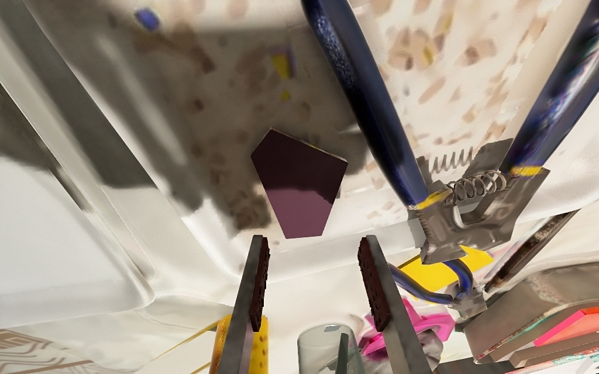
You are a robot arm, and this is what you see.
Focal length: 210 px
What's the distance to the blue-handled tile nippers located at <536, 146> from the camera position in centimetres?
Answer: 11.2cm.
ok so the dark tile shard located at <284, 169> and the blue-handled pliers located at <468, 295>, which one is further away from the camera in this shot
Answer: The blue-handled pliers.
Which of the spot at <478, 183> and the tile box located at <560, 286> is the camera farther from?
Answer: The tile box located at <560, 286>.
